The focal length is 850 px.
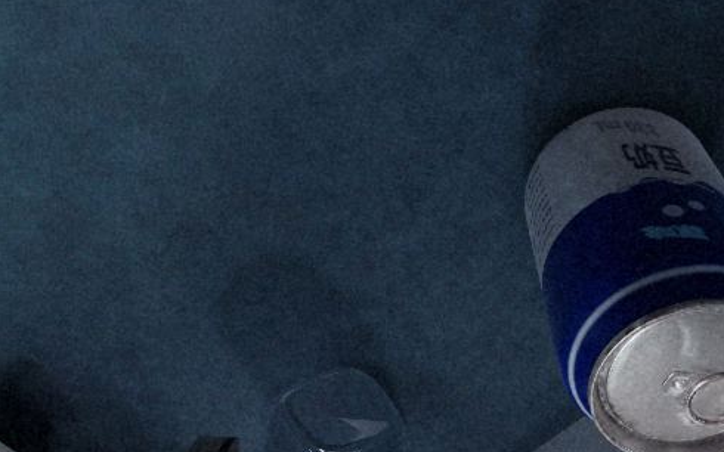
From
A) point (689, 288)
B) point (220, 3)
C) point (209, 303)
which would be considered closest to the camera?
point (689, 288)

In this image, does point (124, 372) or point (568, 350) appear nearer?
point (568, 350)

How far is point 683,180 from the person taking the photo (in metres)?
0.24

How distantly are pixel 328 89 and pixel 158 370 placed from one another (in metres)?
0.15

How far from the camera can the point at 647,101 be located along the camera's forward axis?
30.0 centimetres

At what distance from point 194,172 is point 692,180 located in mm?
176

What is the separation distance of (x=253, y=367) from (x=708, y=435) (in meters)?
0.20

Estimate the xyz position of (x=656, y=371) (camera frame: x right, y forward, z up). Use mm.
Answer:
(77, 217, -38)

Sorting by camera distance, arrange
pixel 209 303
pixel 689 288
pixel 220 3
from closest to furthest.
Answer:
pixel 689 288 < pixel 220 3 < pixel 209 303

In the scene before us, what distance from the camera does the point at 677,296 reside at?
0.681 ft

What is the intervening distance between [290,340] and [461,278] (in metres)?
0.08

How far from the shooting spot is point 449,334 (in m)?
0.35

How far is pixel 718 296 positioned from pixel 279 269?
0.599 ft

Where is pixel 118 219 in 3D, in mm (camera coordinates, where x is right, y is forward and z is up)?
(-95, 335, 2)

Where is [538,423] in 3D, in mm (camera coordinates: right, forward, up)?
(80, 378, -90)

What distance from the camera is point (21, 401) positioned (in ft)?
1.27

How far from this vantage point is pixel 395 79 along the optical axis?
0.30 meters

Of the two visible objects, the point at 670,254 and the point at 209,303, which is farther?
the point at 209,303

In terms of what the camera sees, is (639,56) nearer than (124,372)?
Yes

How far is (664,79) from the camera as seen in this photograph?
296 millimetres

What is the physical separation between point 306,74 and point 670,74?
0.12 meters

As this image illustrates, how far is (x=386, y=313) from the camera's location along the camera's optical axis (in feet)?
1.15

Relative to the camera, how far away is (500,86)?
300 mm
